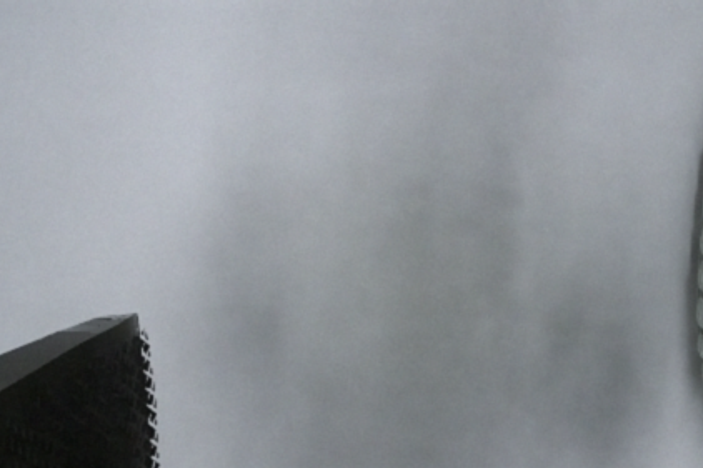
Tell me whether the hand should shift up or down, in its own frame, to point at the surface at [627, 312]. Down.
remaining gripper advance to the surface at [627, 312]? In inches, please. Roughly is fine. 6 inches.
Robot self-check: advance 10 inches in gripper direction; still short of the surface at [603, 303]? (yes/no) No.
